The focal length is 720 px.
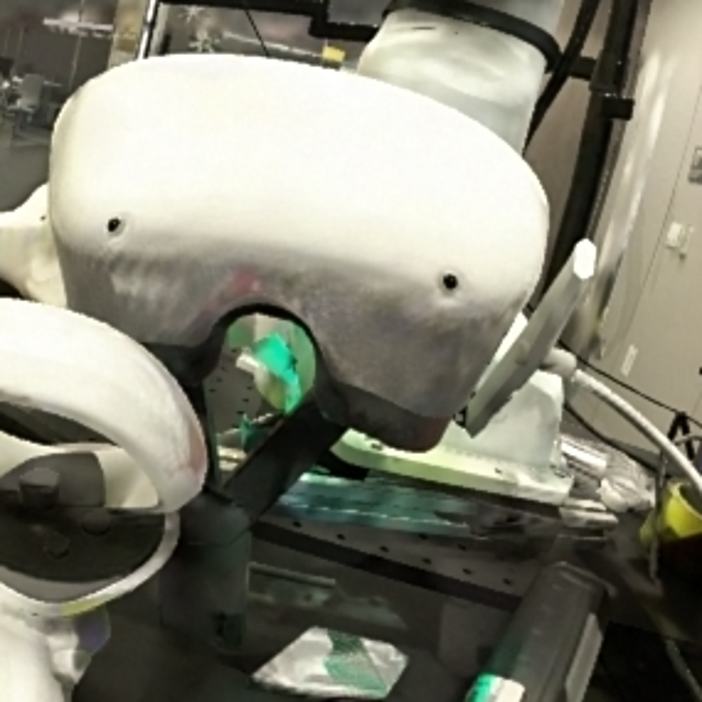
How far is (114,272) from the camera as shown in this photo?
8.19 inches

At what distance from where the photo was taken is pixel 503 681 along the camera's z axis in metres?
0.280

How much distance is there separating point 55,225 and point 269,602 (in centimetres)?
21.1

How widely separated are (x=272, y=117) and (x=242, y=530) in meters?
0.159

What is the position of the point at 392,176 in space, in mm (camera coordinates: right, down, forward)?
(13, -50, 205)

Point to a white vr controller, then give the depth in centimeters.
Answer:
(38, 589), 17.7 centimeters

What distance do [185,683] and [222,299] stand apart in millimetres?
164

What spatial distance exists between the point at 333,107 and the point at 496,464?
0.273 meters

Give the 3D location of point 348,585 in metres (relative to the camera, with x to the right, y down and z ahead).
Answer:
(0.001, 0.124, 0.372)

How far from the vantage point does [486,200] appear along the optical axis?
0.213 metres

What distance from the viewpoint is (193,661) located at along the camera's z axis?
27.9 cm

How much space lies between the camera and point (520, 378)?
269 millimetres

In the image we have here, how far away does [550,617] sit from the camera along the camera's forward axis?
0.347m

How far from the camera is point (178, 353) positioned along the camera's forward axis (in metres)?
0.238

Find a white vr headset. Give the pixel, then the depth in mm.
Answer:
(205, 237), 193 mm

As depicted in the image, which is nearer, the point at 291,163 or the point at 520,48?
the point at 291,163

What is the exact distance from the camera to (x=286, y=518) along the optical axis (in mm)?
393
